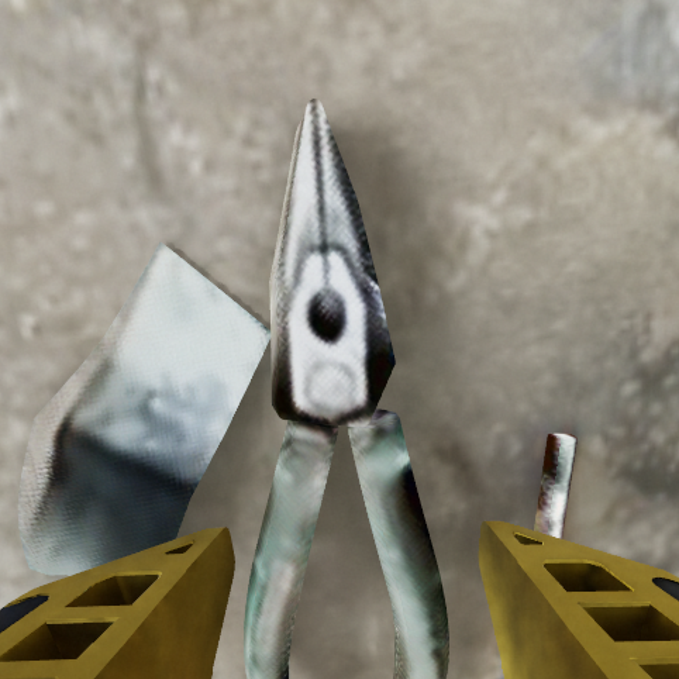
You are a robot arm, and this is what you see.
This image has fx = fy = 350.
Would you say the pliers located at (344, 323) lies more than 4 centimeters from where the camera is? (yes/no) yes
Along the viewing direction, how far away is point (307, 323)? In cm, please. 7.8 centimeters
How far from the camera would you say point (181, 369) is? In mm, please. 92 millimeters
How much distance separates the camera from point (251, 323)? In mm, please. 92 millimeters
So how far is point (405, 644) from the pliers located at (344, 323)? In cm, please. 8.4 centimeters
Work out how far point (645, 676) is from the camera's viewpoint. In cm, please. 3.5 centimeters
